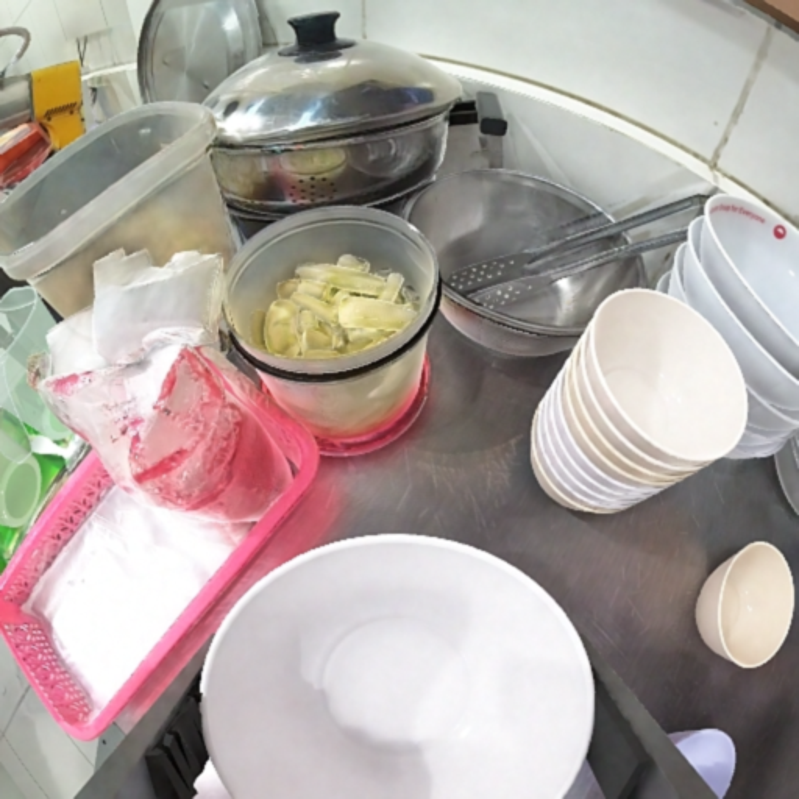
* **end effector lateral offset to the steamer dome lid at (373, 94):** Left by 16 millimeters
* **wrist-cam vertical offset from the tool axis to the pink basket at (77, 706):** Down by 142 millimeters
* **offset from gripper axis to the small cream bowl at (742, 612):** Right by 275 millimeters / down by 100 millimeters
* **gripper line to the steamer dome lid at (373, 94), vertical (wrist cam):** Up by 270 millimeters
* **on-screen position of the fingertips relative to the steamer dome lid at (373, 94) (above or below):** Below
